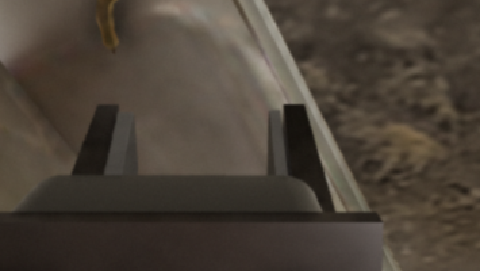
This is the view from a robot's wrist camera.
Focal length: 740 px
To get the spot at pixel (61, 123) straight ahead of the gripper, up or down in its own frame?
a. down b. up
a.
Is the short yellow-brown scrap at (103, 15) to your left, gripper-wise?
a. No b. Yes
b.
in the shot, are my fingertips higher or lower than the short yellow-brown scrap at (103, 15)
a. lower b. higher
a.
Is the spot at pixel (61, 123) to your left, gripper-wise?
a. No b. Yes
b.
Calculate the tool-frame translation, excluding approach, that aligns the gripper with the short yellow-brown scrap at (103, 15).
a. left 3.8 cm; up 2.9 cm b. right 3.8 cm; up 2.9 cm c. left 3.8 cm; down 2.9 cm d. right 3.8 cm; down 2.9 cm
c.
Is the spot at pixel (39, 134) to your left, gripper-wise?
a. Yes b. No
a.
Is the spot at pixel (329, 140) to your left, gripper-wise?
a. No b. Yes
a.
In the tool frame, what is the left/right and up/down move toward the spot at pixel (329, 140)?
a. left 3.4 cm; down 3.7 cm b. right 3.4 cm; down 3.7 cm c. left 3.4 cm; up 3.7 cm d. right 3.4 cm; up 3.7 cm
b.
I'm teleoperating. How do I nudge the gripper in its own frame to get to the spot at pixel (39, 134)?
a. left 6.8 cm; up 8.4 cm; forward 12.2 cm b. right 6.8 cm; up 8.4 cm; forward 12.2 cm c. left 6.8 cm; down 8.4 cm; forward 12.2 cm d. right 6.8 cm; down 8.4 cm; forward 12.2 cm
c.
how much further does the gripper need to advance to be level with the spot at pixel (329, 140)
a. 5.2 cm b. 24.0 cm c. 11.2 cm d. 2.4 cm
a.
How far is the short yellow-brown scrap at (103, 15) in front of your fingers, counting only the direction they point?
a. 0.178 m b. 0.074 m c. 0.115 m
c.
